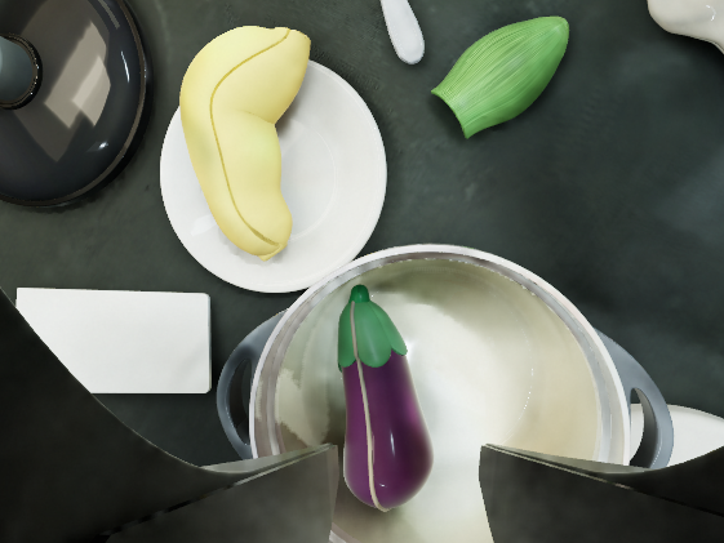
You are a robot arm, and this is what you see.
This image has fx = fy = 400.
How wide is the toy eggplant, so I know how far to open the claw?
Best guess: 0.029 m.
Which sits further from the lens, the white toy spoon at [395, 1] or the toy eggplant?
I'd go with the white toy spoon.
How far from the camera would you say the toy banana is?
Looks like 0.145 m.
